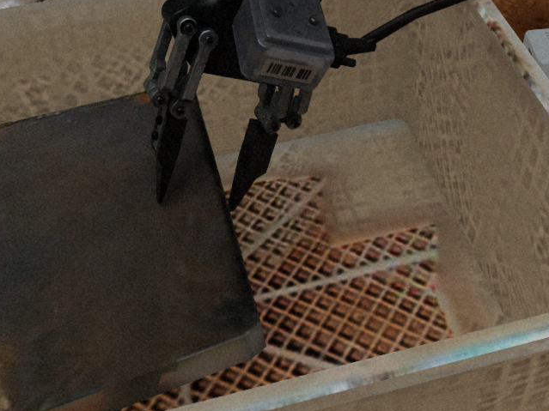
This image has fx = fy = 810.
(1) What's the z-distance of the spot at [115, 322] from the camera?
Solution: Close to 442 millimeters.
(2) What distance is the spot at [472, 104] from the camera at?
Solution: Looks like 532 millimeters.
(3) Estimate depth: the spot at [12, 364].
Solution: Approximately 432 millimeters.
